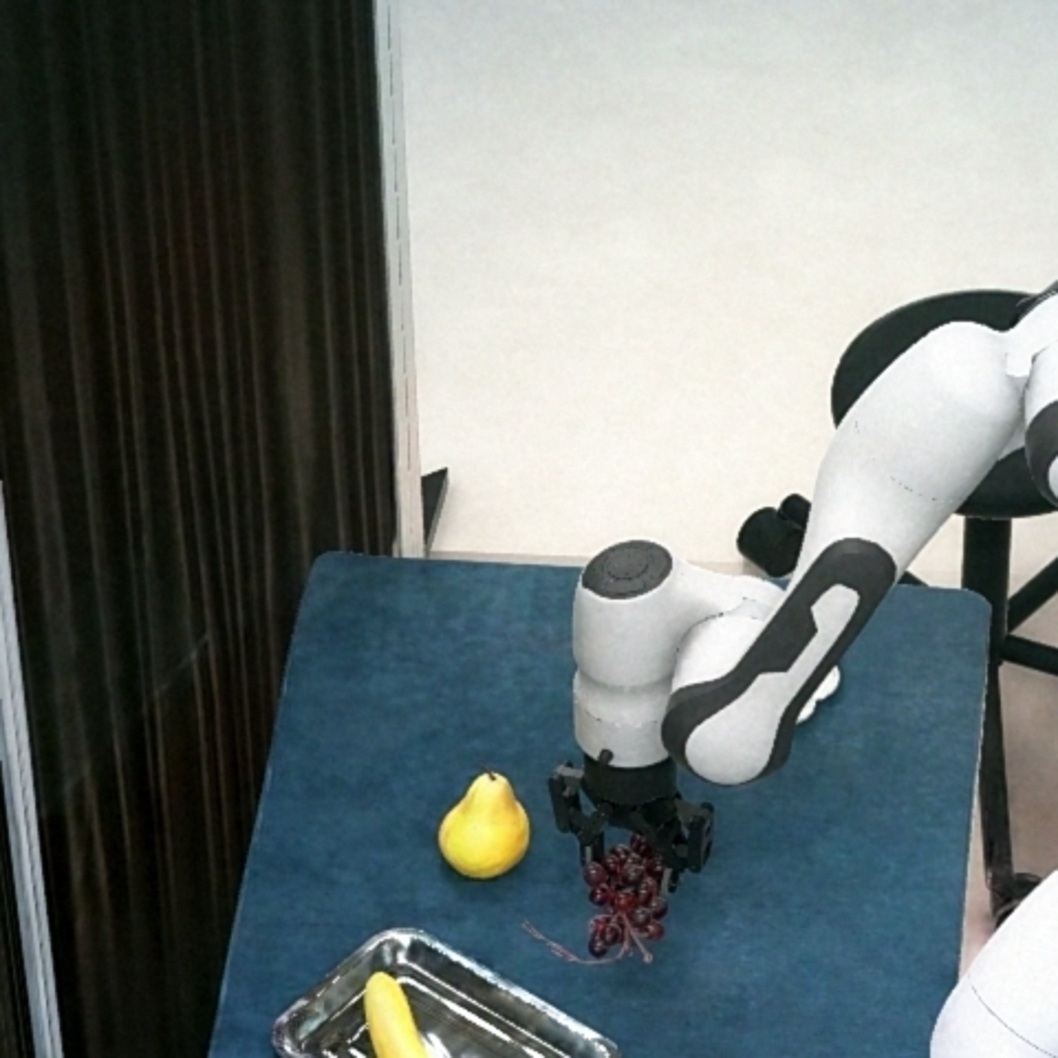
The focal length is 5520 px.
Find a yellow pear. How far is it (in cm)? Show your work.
Location: (477, 836)
Edges: (460, 870), (513, 794)
Size in the image = √((513 - 460)² + (870 - 794)²) = 93 px
Real size ≈ 7.8 cm
Distance = focal length · real size / size in the image = 5520 · 7.8 / 93 = 463.0 cm
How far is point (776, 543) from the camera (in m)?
5.97
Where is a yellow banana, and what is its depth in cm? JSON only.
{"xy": [389, 1001], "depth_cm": 446.1}
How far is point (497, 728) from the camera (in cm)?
475.9
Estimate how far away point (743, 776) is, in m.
4.22
